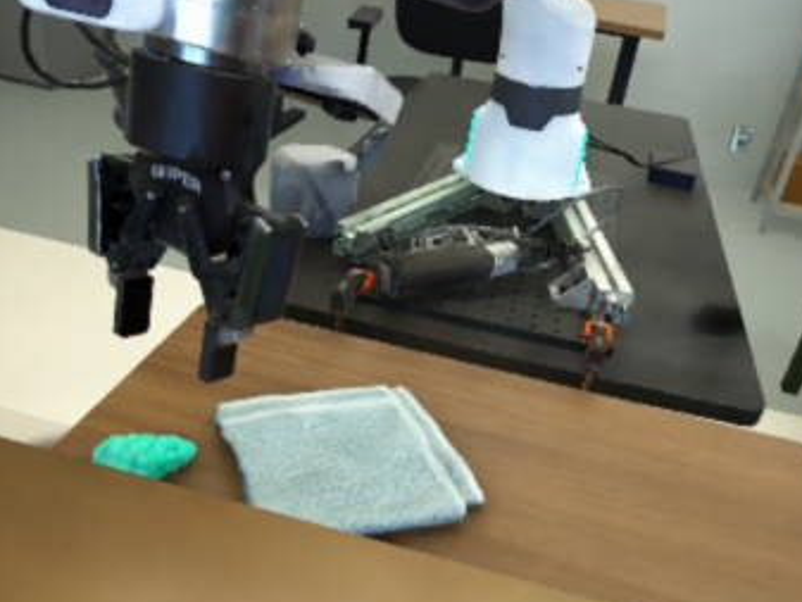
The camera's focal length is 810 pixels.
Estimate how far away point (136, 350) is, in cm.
200.4
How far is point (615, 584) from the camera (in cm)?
59.3
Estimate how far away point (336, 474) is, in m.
0.629
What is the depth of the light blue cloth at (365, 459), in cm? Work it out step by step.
Real span ~ 17.4 cm
Endpoints: (240, 472), (454, 451)
Span in the image = sqrt((454 - 240)**2 + (472 - 451)**2) = 215 px
Depth = focal length * real span / span in the image = 810 * 17.4 / 215 = 65.6 cm
